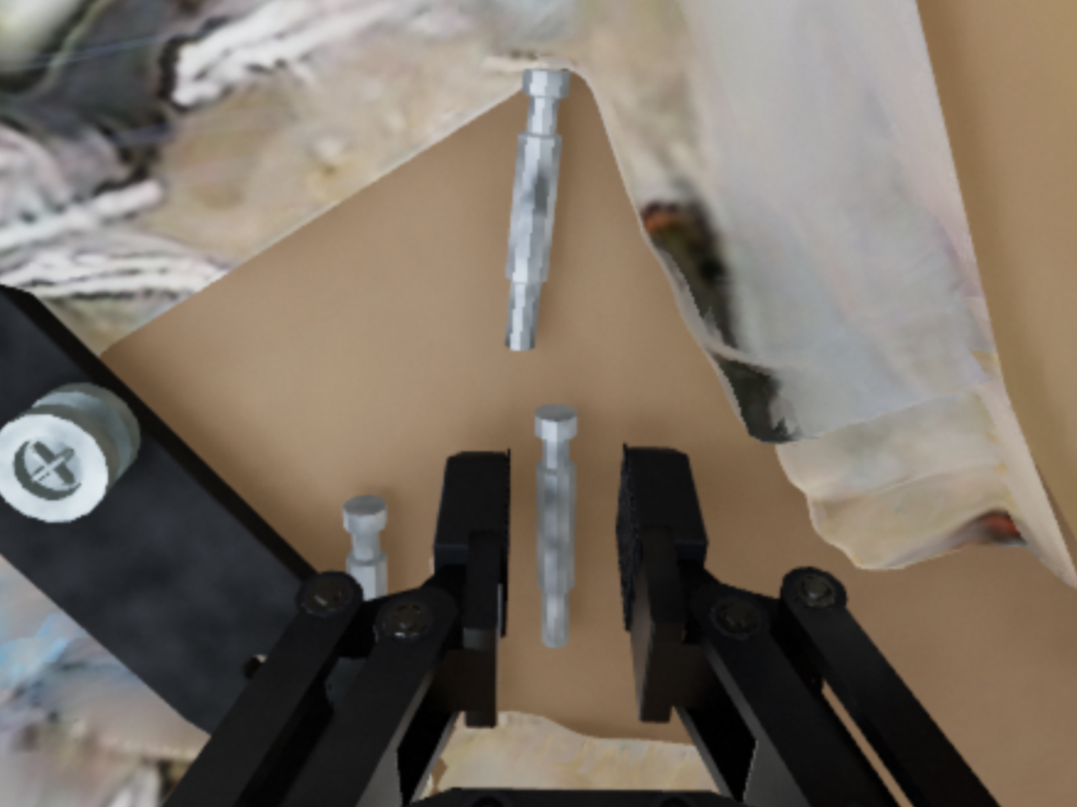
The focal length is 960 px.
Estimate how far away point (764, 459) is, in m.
0.143
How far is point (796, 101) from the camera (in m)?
0.094
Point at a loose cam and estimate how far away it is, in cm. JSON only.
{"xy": [33, 459], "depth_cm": 12.1}
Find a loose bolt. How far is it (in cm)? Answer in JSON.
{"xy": [555, 621], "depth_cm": 14.4}
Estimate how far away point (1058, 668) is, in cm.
15.3
